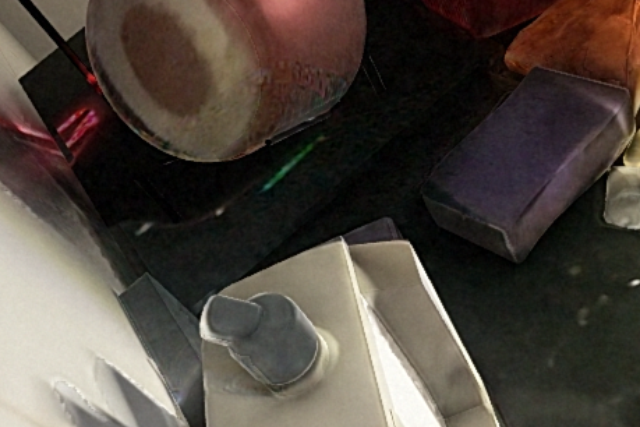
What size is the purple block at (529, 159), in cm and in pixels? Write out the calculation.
True size ≈ 12.2 cm
Opposite edges: (459, 235), (601, 82)
Apparent size = √((601 − 459)² + (235 − 82)²) = 209 px
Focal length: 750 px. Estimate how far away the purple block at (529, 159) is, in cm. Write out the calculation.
Depth = focal length × true size / apparent size = 750 × 12.2 / 209 = 43.8 cm
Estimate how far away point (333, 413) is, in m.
0.278
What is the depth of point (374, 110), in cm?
56.0
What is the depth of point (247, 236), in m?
0.539
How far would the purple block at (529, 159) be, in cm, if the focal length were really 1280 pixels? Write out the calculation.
Depth = focal length × true size / apparent size = 1280 × 12.2 / 209 = 74.7 cm
